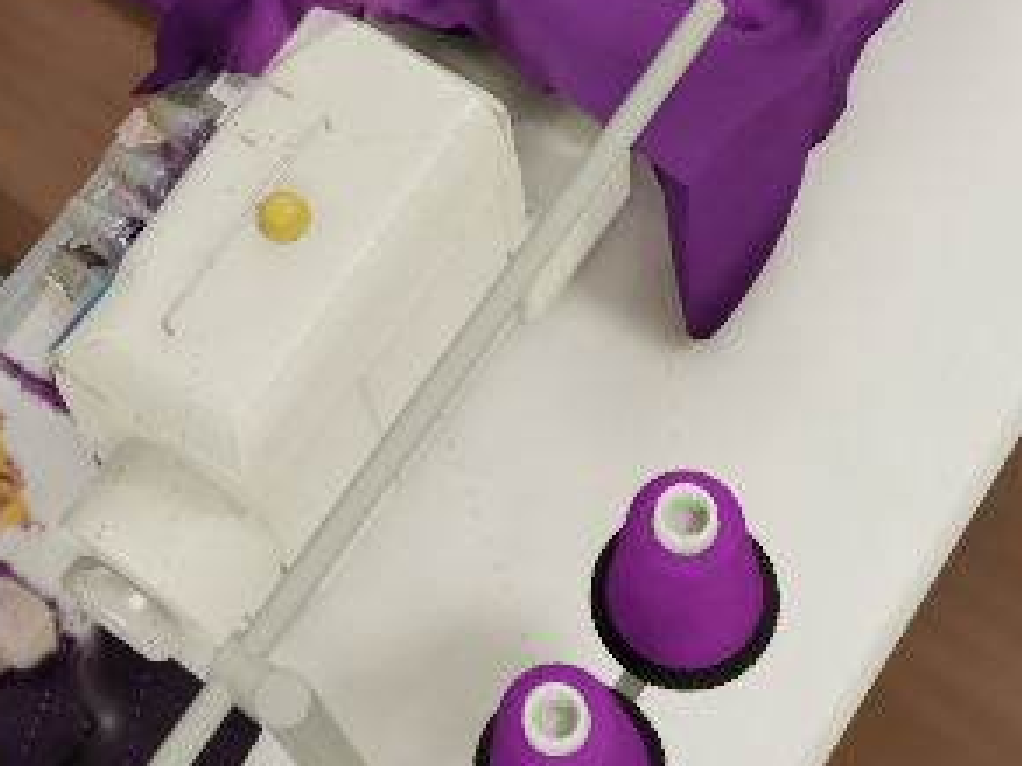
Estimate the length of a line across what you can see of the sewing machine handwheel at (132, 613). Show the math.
Actual span ≈ 6.4 cm
Edge pixels: (70, 567), (175, 646)
Span in pixels = √((175 − 70)² + (646 − 567)²) = 131 px
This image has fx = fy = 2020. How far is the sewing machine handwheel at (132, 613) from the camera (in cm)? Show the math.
Distance = focal length × actual span ÷ span in pixels = 2020 × 6.4 ÷ 131 = 98.7 cm
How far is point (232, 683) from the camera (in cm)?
46.0
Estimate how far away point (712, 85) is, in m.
1.07
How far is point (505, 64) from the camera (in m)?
1.12
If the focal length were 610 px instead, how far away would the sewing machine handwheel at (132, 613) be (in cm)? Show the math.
Distance = focal length × actual span ÷ span in pixels = 610 × 6.4 ÷ 131 = 29.8 cm
